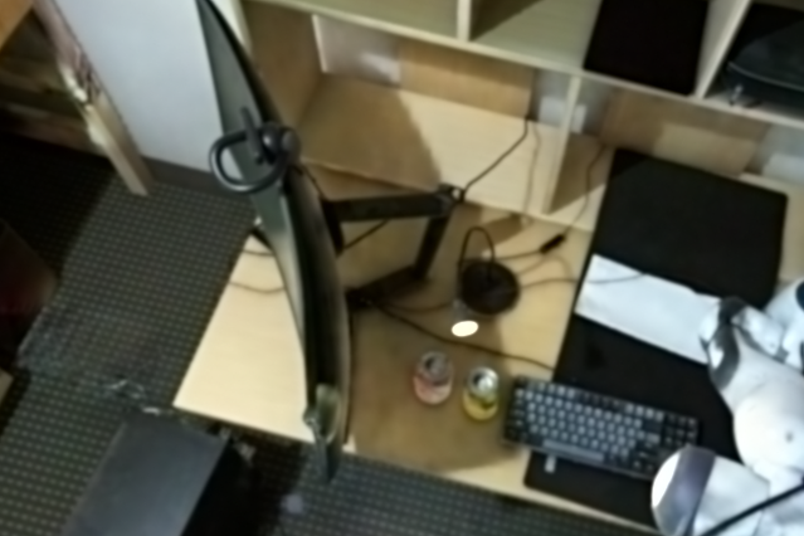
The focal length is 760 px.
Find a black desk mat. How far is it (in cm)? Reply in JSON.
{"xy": [721, 234], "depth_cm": 164.9}
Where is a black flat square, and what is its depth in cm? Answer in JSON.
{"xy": [628, 29], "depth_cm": 126.5}
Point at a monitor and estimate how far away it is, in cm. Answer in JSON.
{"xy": [248, 118], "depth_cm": 101.0}
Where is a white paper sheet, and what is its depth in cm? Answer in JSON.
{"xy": [676, 330], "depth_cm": 155.9}
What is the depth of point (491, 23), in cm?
127.1
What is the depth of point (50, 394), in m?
2.183
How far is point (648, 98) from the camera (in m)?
1.585
